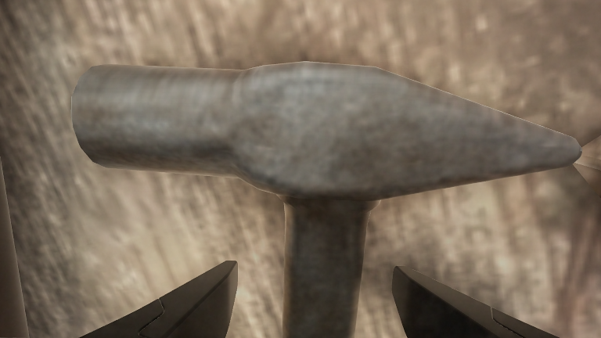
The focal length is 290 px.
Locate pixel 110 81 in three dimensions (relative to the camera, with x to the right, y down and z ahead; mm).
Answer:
(-55, -25, 85)

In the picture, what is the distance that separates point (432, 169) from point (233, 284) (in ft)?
0.232

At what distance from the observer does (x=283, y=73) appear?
74 mm

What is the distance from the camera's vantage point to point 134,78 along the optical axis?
0.277ft

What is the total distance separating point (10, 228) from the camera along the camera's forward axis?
130mm

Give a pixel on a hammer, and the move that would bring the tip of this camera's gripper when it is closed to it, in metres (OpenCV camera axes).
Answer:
[361, 151], offset (0.010, -0.044, -0.032)

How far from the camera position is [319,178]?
0.078 metres

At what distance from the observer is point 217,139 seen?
8.0cm

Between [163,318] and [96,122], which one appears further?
[96,122]

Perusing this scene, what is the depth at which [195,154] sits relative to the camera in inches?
3.29

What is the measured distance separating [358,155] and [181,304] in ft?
0.180

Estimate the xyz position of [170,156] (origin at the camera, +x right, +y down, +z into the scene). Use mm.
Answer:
(-38, -4, 85)

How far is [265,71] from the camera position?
7.6 cm

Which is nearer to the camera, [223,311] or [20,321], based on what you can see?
[223,311]

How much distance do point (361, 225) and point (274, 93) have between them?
4.5 cm

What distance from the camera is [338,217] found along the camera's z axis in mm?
84

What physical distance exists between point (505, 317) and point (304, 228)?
0.173 ft

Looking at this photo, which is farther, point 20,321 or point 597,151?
point 20,321
